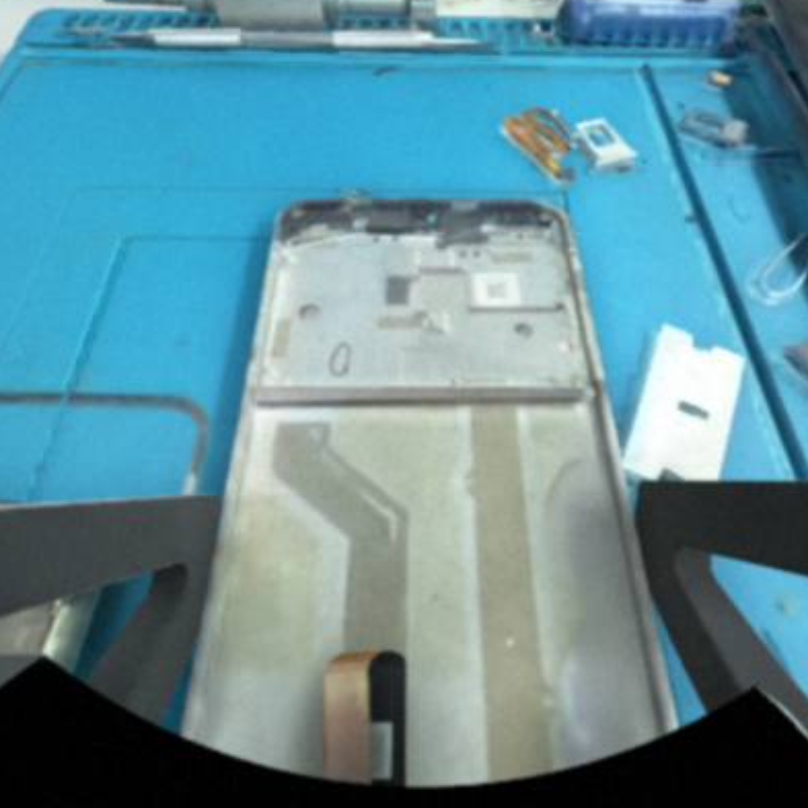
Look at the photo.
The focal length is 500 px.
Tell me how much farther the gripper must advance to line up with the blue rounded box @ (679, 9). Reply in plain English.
107 millimeters or so.
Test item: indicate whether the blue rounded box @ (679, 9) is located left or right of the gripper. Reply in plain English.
Right, I think.
